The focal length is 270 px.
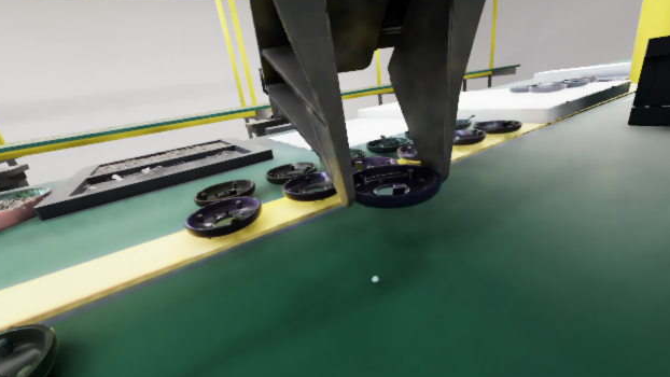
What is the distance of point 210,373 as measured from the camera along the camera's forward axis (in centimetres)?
7.6

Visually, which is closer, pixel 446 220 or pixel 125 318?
pixel 125 318

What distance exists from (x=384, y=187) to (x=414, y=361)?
0.08 metres

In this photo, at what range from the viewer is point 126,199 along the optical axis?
0.782 feet

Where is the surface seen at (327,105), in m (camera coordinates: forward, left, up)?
(0.096, 0.002, 0.030)

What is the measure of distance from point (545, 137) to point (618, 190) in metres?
0.13

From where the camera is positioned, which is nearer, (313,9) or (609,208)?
(313,9)

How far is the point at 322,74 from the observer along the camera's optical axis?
0.09 metres

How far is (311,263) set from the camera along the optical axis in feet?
0.39

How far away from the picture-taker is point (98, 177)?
0.30m

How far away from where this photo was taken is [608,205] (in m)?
0.13

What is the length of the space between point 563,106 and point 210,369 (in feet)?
1.29

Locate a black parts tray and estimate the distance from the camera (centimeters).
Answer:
(80, 197), 22.2 centimeters

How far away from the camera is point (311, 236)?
14.0 centimetres

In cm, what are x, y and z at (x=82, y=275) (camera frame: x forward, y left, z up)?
(12.9, 12.2, -4.2)

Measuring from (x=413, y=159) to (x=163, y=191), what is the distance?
22.7 centimetres

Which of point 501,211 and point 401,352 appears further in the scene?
point 501,211

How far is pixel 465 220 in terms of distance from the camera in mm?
134

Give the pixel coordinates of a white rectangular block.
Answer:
[561,74]
